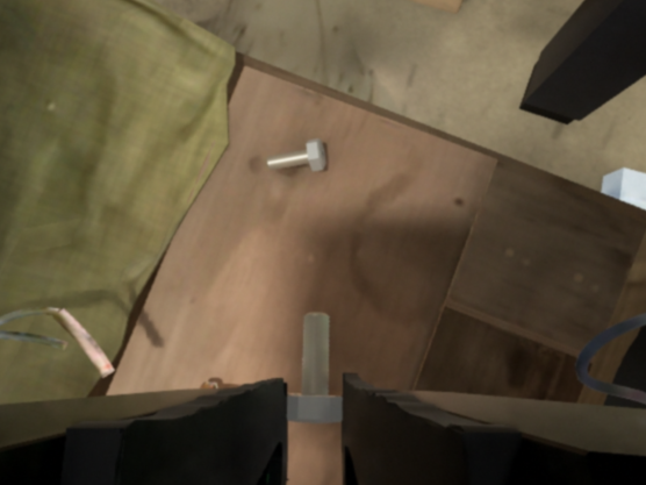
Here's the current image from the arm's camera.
> Depth estimate for the cable at column 639, row 396, please. In cm, please. Tell me briefly.
11.4 cm or so.
> what is distance of the spot at column 26, row 335 to the camera
In cm, please. Tell me briefly.
Depth: 11.7 cm.
> Identify the one closer to the camera: the spot at column 63, row 121 or the spot at column 280, row 454. Tell me briefly.
The closer one is the spot at column 280, row 454.
